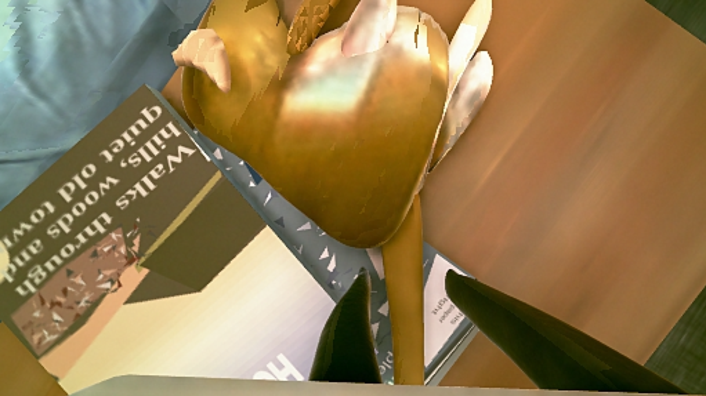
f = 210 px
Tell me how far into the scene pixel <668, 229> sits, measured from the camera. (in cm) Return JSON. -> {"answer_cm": 16.4}
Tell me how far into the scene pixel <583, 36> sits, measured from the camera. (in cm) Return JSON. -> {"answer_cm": 16.4}
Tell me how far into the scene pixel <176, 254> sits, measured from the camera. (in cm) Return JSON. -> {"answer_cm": 15.5}
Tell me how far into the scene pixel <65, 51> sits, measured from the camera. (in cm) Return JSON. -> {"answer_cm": 26.0}
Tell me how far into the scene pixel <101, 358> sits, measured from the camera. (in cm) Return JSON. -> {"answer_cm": 15.6}
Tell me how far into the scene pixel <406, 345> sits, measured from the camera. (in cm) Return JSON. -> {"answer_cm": 13.4}
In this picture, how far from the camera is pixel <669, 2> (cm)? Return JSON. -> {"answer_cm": 62.3}
